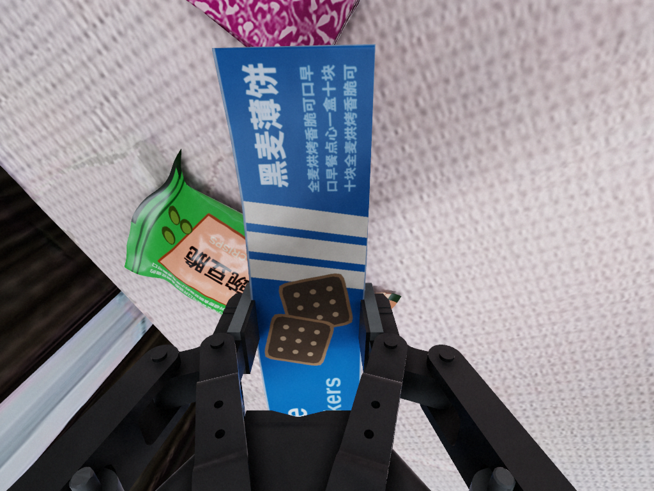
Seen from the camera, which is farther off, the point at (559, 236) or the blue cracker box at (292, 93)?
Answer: The point at (559, 236)
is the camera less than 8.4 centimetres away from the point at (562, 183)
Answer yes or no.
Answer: No
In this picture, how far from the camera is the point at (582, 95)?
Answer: 17.8 centimetres
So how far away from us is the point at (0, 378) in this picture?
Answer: 27.9 centimetres
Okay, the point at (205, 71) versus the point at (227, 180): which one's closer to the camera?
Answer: The point at (205, 71)
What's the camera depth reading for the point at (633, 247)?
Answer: 21.4 centimetres
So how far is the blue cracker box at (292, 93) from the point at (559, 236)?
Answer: 20.2 centimetres
